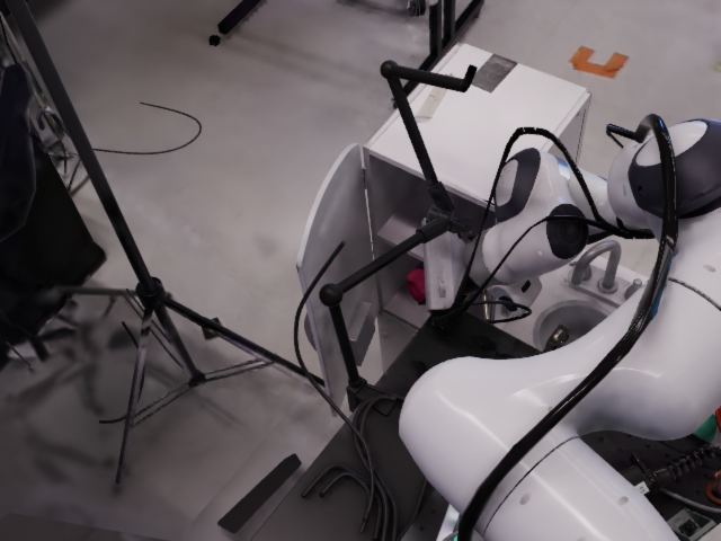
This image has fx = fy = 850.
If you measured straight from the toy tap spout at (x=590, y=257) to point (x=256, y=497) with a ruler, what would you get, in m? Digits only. 0.859
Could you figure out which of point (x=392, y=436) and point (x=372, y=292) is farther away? point (x=372, y=292)
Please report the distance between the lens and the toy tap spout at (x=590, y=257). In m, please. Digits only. 1.470
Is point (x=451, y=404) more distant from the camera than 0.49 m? yep
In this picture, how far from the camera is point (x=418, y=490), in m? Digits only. 1.080
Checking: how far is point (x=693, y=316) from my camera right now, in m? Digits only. 0.657
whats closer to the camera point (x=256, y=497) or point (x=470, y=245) point (x=470, y=245)
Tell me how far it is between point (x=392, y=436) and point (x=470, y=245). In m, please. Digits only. 0.292
